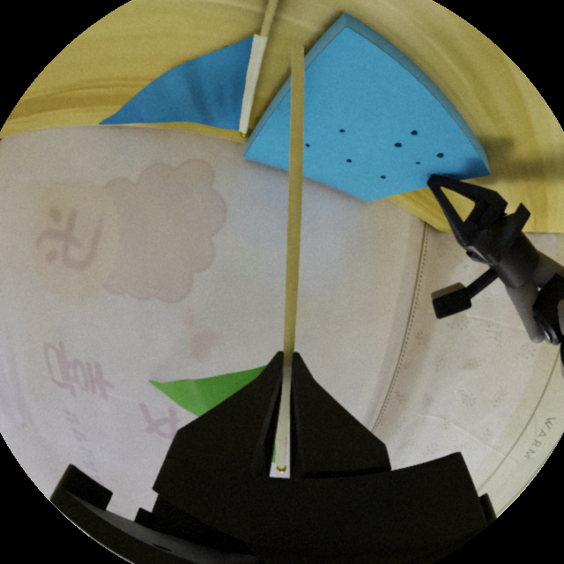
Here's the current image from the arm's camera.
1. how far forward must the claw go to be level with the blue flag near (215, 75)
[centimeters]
8.1
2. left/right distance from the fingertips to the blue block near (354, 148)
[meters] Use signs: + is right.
+0.059
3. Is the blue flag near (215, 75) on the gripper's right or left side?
left
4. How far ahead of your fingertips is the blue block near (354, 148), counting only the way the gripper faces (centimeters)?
13.0
